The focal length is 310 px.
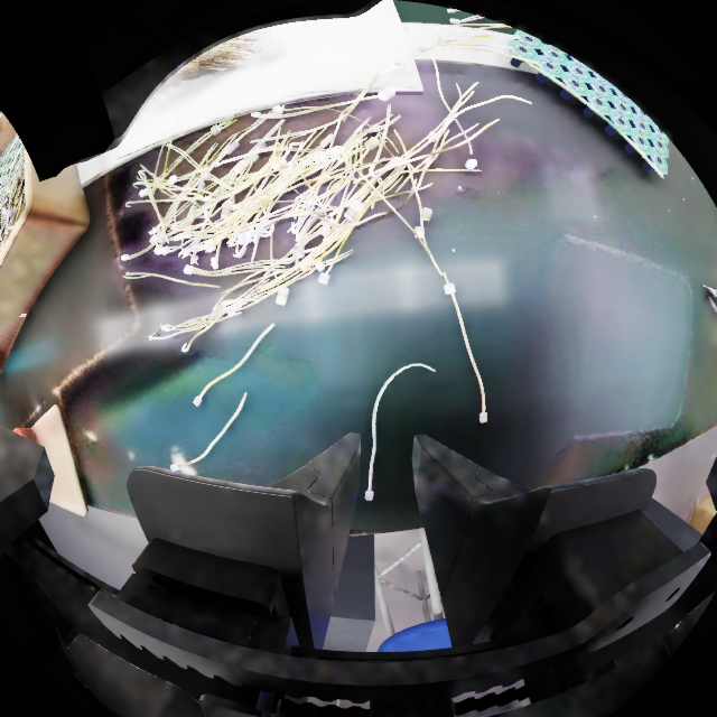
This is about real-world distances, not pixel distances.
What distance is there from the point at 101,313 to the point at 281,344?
12.5 cm

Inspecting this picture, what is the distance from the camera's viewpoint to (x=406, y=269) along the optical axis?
5.23 inches

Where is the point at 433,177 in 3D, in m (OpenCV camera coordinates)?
(0.036, -0.087, 0.126)

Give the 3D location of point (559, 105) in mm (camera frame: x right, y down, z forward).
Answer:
(125, -158, 115)

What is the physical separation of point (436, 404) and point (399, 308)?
4.8 cm

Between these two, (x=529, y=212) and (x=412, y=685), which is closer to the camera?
(x=412, y=685)

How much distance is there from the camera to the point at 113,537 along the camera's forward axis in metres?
0.96

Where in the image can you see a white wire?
[368,493]

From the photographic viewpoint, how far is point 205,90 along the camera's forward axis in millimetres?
119

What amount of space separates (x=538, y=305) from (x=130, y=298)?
0.22 m

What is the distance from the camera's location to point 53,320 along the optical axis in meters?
0.14

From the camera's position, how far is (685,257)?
12.1 cm

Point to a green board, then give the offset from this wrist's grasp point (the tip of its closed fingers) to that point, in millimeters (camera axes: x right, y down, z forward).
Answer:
(616, 126), offset (143, -171, -11)

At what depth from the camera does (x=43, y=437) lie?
6.00 inches

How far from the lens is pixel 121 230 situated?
13.4cm

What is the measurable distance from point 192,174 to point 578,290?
0.21 m

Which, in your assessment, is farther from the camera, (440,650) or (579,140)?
(579,140)

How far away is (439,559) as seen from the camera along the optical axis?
68 millimetres
